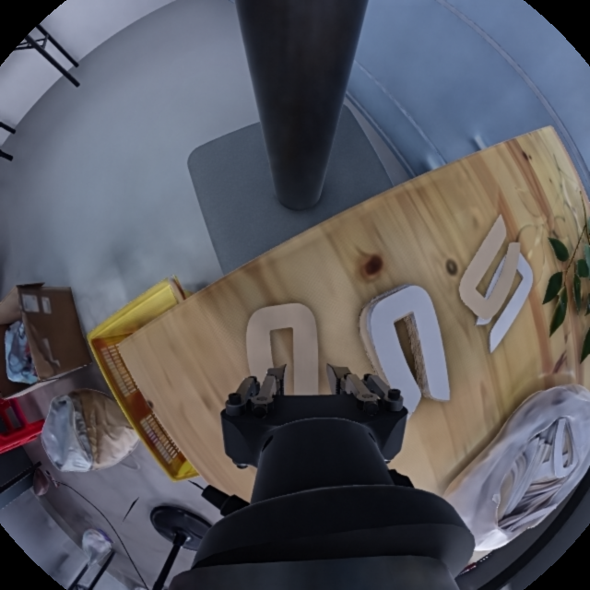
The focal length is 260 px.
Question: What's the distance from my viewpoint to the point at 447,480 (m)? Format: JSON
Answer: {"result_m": 0.236}

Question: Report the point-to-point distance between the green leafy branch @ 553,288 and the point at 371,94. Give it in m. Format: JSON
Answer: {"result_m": 0.964}

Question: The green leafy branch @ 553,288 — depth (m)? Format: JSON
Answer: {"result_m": 0.229}

